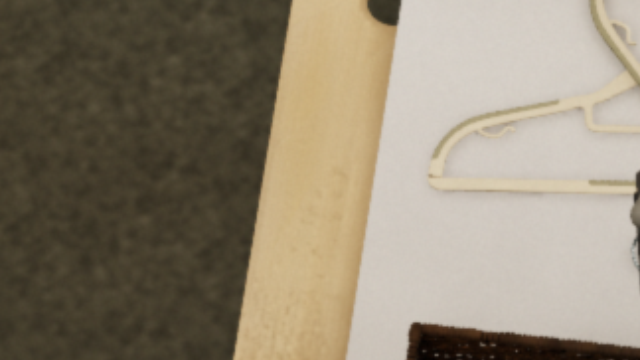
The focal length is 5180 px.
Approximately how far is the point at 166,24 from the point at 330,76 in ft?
2.42

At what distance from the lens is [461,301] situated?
4371 mm

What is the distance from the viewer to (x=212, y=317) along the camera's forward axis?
16.628 ft

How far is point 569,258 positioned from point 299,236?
233mm

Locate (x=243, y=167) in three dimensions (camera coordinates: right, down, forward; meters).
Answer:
(-0.075, -0.013, 5.131)

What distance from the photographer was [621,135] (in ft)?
14.52

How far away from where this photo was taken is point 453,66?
4459 mm

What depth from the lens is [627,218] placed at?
14.423 feet

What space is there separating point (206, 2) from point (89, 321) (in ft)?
1.18

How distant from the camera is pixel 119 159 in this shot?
16.861ft

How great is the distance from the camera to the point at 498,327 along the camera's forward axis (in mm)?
4361

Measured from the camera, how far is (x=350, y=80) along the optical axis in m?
4.48

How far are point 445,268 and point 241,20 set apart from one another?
0.86 meters

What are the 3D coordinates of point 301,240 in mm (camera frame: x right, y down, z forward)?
(-16, 51, 4419)

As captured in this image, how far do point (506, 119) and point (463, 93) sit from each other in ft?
0.15

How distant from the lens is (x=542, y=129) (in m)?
4.43

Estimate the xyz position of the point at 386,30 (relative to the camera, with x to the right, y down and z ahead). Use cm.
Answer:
(5.7, -12.9, 449.5)
